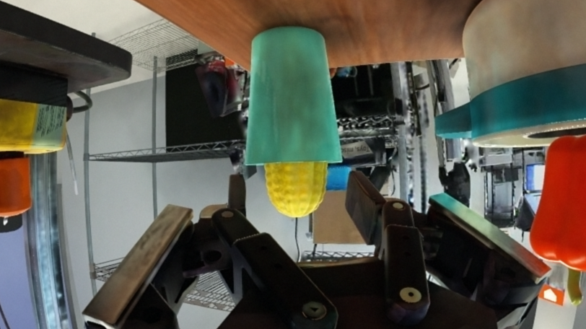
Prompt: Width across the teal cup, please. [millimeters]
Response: approx. 40 millimeters

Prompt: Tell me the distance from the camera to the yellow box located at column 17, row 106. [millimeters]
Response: approx. 187 millimeters

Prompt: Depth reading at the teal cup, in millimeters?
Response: approx. 149 millimeters

